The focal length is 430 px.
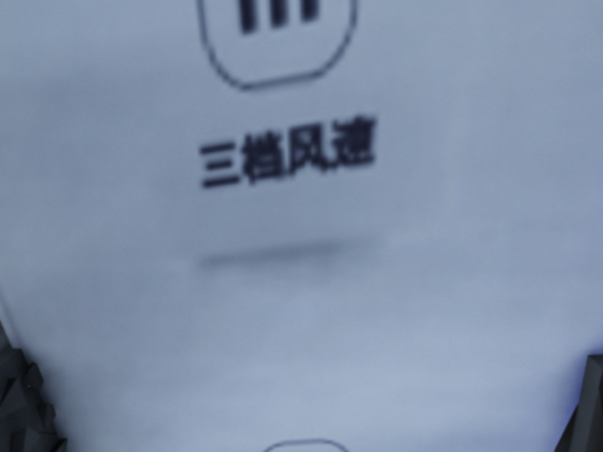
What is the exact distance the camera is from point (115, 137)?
3.4 centimetres

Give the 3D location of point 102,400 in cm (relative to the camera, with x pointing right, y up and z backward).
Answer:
(-2.1, -1.9, -4.6)

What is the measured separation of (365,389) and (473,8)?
3.3 centimetres

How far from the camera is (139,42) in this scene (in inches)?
1.21

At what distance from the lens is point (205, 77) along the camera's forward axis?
3.1cm

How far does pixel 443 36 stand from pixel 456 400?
1.28 inches

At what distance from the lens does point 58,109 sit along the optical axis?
0.109 ft

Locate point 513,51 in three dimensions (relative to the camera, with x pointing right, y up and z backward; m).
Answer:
(0.014, 0.012, -0.029)

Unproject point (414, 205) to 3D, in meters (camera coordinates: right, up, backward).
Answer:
(0.009, 0.002, -0.033)

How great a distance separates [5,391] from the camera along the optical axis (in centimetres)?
4.0

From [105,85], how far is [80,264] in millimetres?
16

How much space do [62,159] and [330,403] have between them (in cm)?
3.3

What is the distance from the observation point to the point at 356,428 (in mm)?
43

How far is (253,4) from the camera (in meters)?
0.029

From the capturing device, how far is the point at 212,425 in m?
0.045

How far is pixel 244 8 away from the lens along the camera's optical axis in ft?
0.096

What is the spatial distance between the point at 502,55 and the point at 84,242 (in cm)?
3.6
